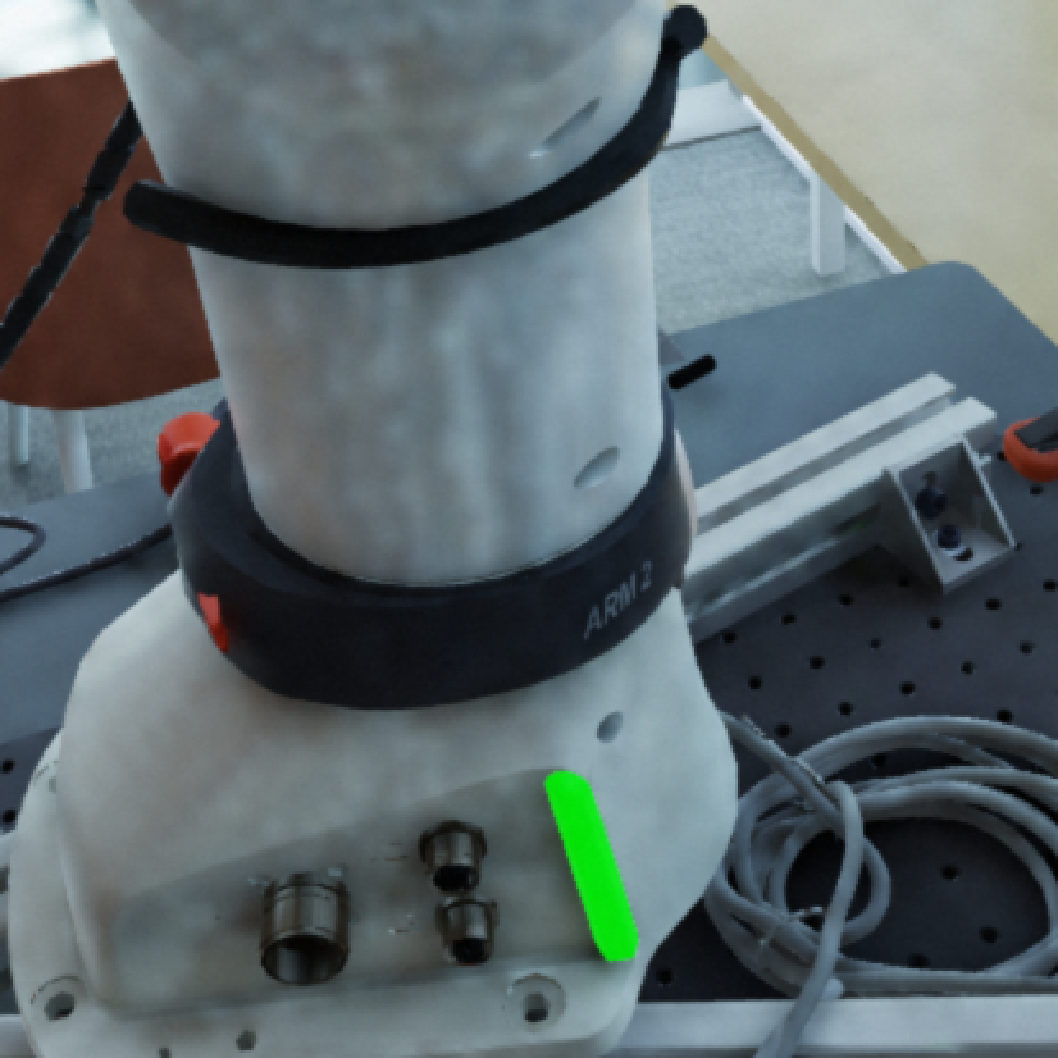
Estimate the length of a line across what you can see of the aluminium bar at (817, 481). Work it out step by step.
Actual size ≈ 5.3 cm
Endpoints: (795, 440), (858, 555)
Size in the image = sqrt((858 - 795)^2 + (555 - 440)^2) = 131 px
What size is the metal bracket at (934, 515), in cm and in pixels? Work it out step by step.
Actual size ≈ 5.3 cm
Endpoints: (907, 458), (966, 581)
Size in the image = sqrt((966 - 907)^2 + (581 - 458)^2) = 136 px
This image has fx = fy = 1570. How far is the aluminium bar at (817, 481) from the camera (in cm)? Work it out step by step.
Distance = focal length * actual size / size in the image = 1570 * 5.3 / 131 = 63.5 cm
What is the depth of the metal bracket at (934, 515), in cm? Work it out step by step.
Distance = focal length * actual size / size in the image = 1570 * 5.3 / 136 = 61.2 cm
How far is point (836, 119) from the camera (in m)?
1.212
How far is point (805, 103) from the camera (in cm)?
123.8
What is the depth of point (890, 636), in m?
0.612
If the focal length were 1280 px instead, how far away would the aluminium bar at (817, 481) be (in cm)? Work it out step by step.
Distance = focal length * actual size / size in the image = 1280 * 5.3 / 131 = 51.8 cm
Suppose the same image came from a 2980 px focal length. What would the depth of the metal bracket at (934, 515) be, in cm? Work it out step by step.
Distance = focal length * actual size / size in the image = 2980 * 5.3 / 136 = 116.1 cm
